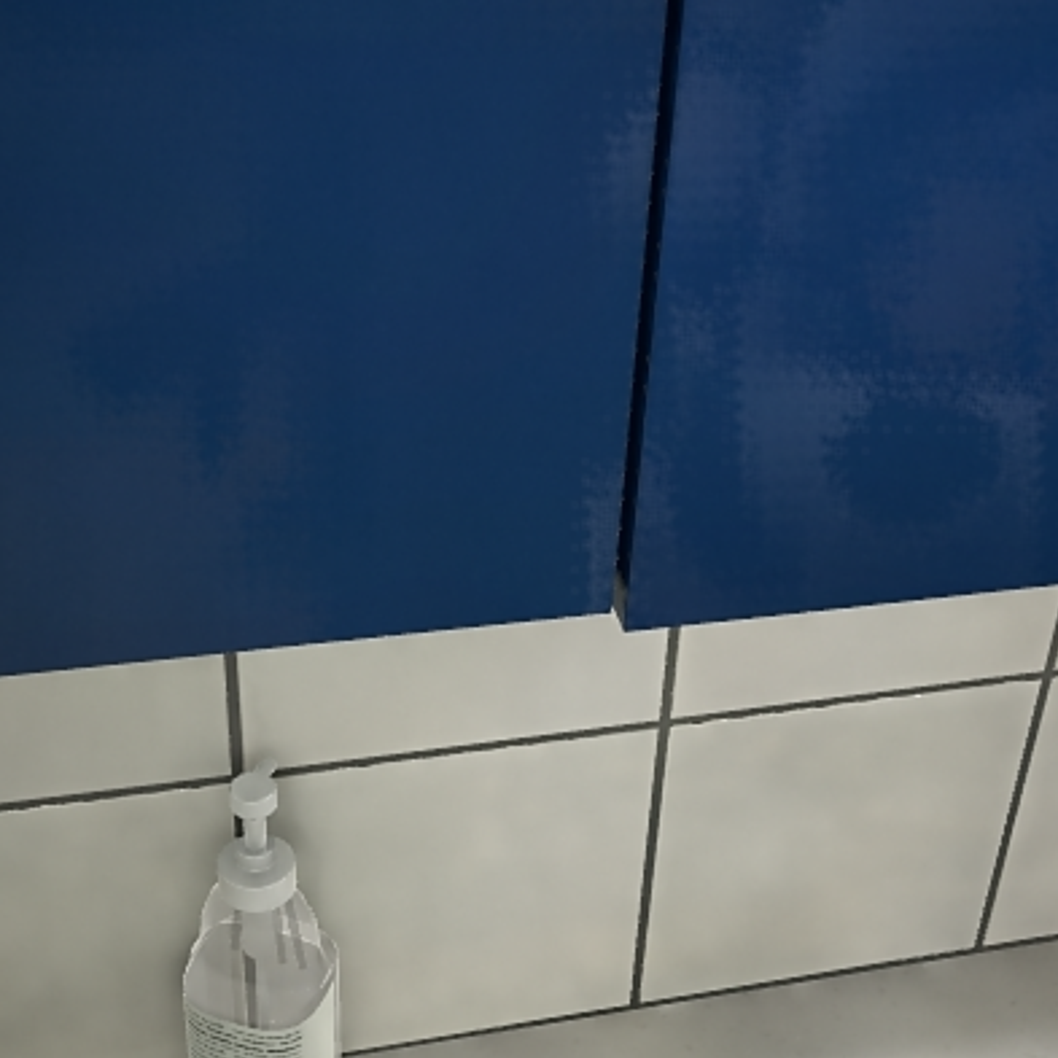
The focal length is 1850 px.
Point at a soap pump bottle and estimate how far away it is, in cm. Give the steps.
Location: (257, 997)
Edge pixels: (188, 963), (338, 959)
Size in pixels = √((338 − 188)² + (963 − 959)²) = 150 px
True size ≈ 6.9 cm
Depth = focal length × true size / size in pixels = 1850 × 6.9 / 150 = 85.1 cm
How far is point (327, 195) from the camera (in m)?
0.288
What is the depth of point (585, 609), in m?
0.348
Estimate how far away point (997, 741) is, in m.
0.951
